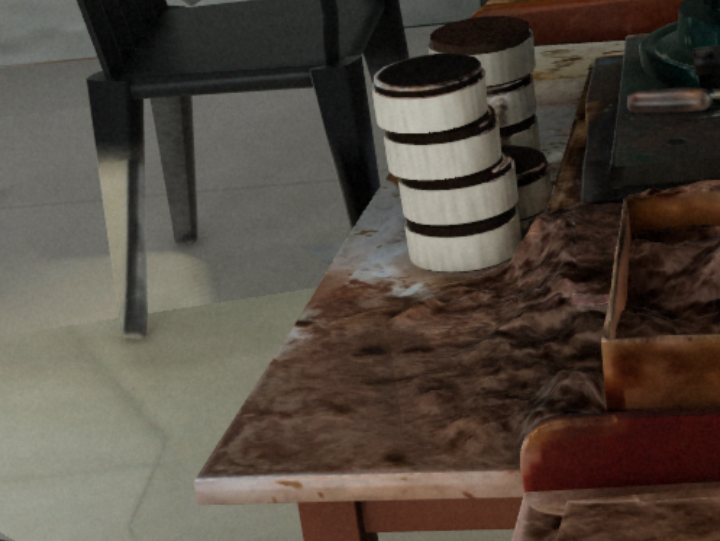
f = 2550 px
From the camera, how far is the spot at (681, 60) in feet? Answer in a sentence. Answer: The camera sees the spot at (681, 60) at a depth of 7.6 feet.
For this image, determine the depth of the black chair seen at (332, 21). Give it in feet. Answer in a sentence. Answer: Relative to the camera, the black chair seen at (332, 21) sits at a depth of 12.8 feet.
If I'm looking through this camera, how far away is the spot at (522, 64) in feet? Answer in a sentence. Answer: From where the picture was taken, the spot at (522, 64) is about 7.4 feet away.
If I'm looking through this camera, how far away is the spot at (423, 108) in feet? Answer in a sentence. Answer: The camera sees the spot at (423, 108) at a depth of 6.7 feet.
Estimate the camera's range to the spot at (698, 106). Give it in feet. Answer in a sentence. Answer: In camera coordinates, the spot at (698, 106) has a depth of 7.3 feet.
